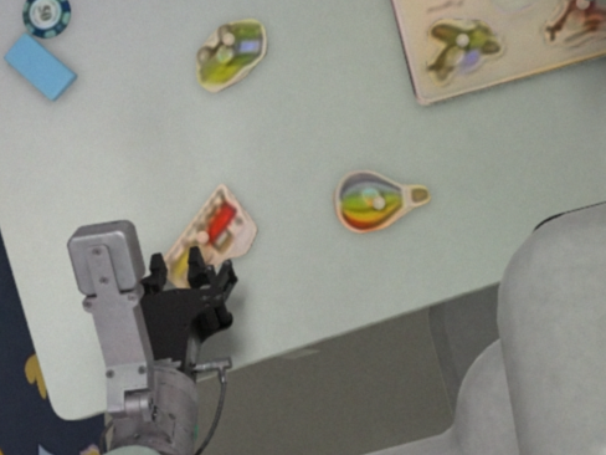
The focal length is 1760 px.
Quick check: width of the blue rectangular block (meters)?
I'd estimate 0.03 m.
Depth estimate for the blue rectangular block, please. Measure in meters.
Roughly 1.41 m.
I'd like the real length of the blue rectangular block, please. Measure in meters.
Around 0.06 m long.
